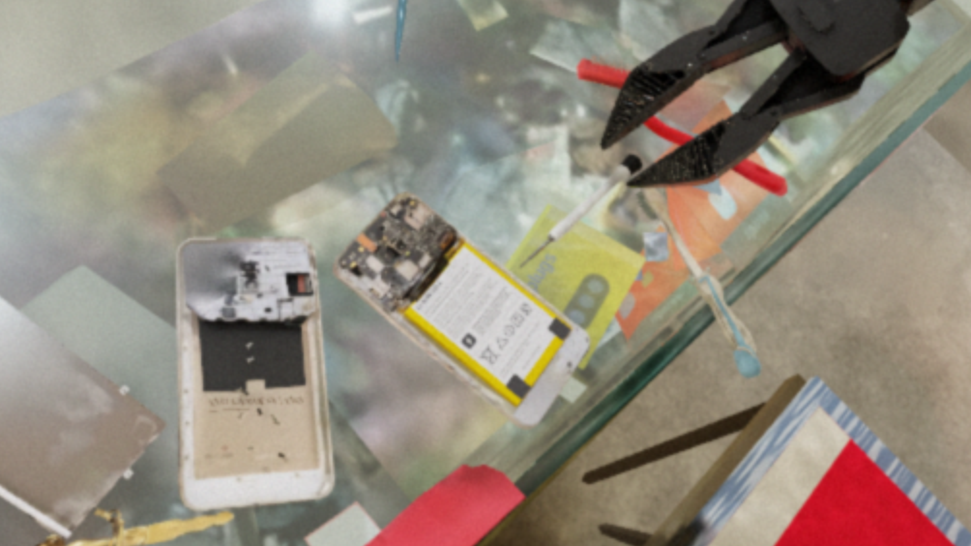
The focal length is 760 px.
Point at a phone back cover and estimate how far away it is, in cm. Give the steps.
Location: (211, 411)
Opposite edges: (178, 375), (324, 371)
Apparent span = sqrt((324 - 178)^2 + (375 - 371)^2) = 146 px
True span ≈ 8.0 cm
Depth = focal length * true span / apparent span = 760 * 8.0 / 146 = 41.6 cm
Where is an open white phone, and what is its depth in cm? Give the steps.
Location: (411, 252)
Opposite edges: (363, 228), (543, 372)
Apparent span = sqrt((543 - 363)^2 + (372 - 228)^2) = 231 px
True span ≈ 14.1 cm
Depth = focal length * true span / apparent span = 760 * 14.1 / 231 = 46.4 cm
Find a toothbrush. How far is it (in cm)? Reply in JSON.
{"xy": [650, 198], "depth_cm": 52.4}
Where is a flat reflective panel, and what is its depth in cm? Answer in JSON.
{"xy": [76, 446], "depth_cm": 39.2}
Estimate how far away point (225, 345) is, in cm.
43.0
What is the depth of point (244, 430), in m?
0.414
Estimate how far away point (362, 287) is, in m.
0.458
